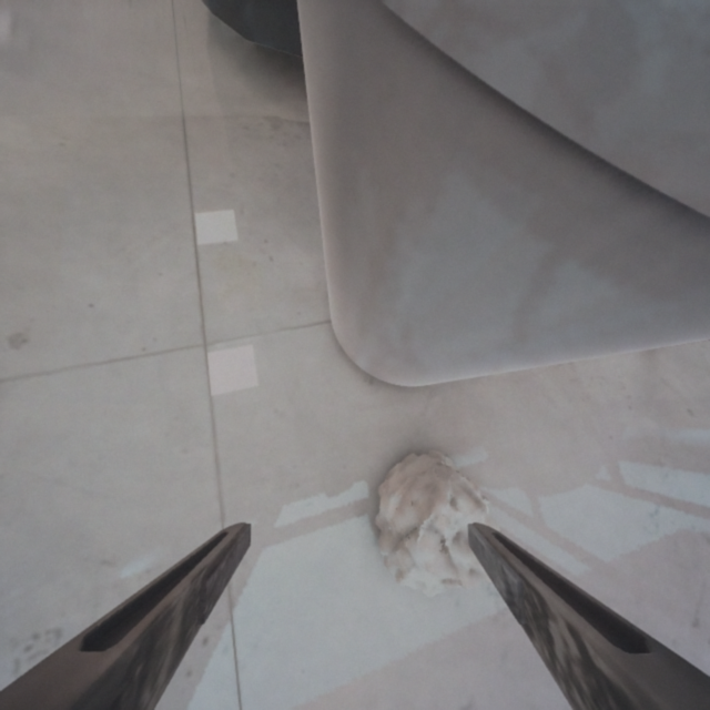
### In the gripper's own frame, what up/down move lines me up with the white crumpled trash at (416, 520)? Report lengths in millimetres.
29 millimetres down

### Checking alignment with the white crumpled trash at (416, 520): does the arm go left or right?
right

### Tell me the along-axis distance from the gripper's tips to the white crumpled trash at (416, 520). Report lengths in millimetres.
approx. 59 millimetres

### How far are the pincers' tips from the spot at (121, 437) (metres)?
approx. 0.251 metres

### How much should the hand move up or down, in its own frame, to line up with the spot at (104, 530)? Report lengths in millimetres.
63 millimetres down

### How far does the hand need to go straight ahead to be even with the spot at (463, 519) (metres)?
approx. 0.053 metres

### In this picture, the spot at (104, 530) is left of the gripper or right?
left

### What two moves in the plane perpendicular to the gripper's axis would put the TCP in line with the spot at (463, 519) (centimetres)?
6.9 centimetres right and 2.5 centimetres down

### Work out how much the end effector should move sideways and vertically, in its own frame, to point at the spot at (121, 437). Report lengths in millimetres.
223 millimetres left and 12 millimetres up

